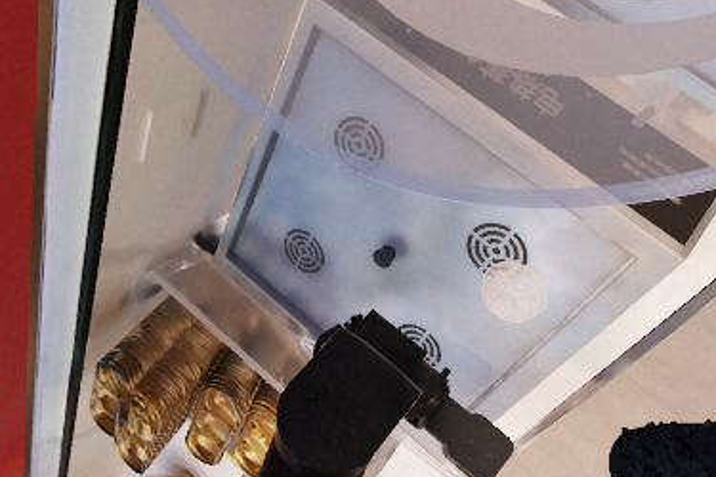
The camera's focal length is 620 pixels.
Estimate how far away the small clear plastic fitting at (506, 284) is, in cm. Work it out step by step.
Actual span ≈ 7.3 cm
Opposite edges: (489, 267), (536, 314)
Span in pixels = sqrt((536 - 489)^2 + (314 - 267)^2) = 66 px
Distance from the camera = focal length * actual span / span in pixels = 620 * 7.3 / 66 = 68.6 cm
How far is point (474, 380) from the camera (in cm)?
82.6
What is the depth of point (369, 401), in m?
0.441
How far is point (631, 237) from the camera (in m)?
0.606
